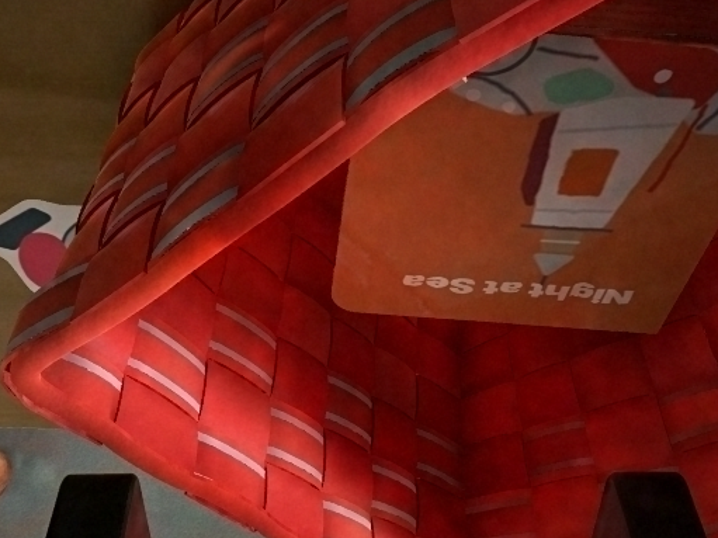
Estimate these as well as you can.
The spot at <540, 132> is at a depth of 6.2 inches.
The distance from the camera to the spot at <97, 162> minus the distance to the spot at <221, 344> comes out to 1.6 inches.
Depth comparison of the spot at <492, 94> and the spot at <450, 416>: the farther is the spot at <450, 416>.
